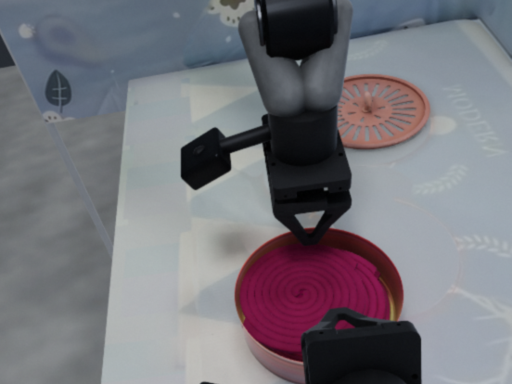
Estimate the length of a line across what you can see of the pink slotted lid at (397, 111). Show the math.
Physical span: about 11.6 cm
Opposite edges: (341, 111), (430, 111)
Span in pixels = 430 - 341 = 89 px
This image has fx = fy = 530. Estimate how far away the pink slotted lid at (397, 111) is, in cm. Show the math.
Distance = focal length * physical span / span in pixels = 530 * 11.6 / 89 = 69.1 cm
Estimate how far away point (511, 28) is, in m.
0.741
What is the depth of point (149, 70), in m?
0.882
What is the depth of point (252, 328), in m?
0.497
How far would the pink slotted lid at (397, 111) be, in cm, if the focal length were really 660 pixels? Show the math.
Distance = focal length * physical span / span in pixels = 660 * 11.6 / 89 = 86.0 cm
